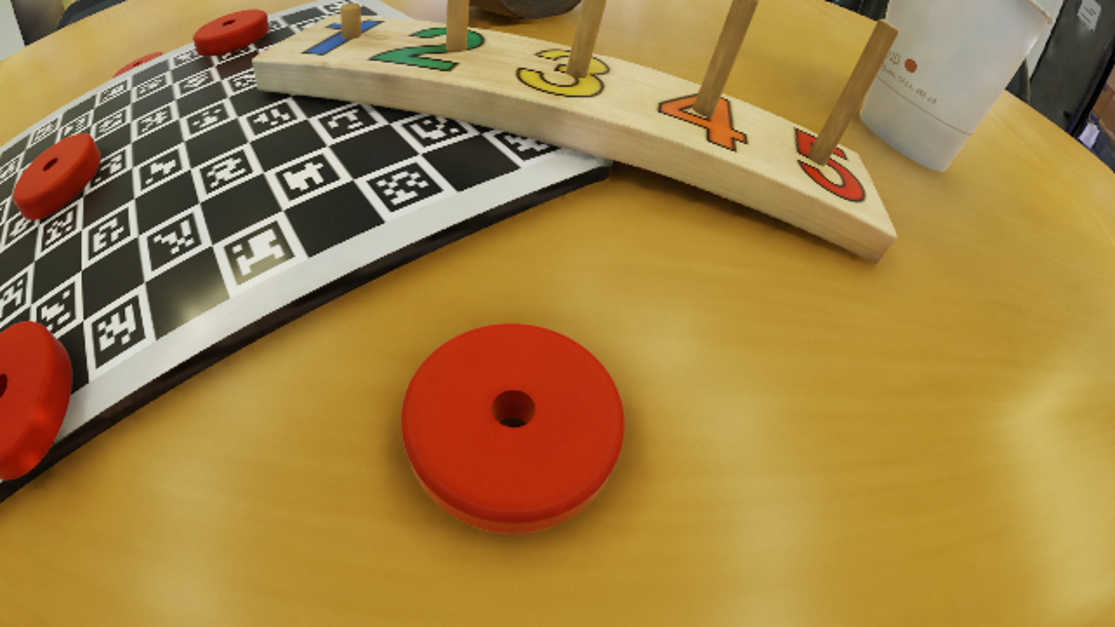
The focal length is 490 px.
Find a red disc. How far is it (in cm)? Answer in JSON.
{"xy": [490, 374], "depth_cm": 8.1}
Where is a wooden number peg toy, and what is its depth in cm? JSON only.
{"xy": [433, 54], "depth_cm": 13.4}
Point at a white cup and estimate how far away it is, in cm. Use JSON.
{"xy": [969, 59], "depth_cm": 13.0}
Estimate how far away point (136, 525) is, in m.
0.066
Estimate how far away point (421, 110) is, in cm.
13.2
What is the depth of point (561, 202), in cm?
12.9
